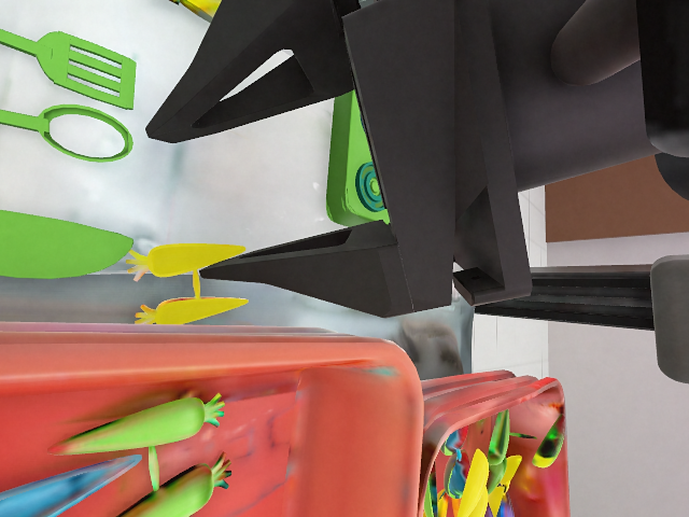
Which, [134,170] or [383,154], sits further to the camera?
[134,170]

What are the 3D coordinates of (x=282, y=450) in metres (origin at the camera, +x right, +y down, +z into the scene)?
(-0.026, 0.079, 0.116)

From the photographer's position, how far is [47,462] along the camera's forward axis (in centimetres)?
6.8

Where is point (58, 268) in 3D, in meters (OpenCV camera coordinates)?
(-0.094, 0.003, 0.086)

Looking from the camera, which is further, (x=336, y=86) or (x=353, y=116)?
(x=353, y=116)

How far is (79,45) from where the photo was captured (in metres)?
0.093

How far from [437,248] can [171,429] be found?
3.59 inches

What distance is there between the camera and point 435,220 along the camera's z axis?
0.228ft

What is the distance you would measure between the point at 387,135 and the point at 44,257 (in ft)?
0.364

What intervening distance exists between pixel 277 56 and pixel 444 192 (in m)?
0.139

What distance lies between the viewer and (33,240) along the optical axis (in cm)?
8.3

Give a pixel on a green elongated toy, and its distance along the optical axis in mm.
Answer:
(496,442), 213 mm

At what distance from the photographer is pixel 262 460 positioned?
0.109 meters

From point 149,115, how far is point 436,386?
194mm

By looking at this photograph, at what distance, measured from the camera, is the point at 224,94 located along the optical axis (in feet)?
0.279

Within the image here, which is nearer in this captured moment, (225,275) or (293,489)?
(225,275)

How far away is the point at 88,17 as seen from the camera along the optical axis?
9.6cm

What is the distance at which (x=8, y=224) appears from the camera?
79mm
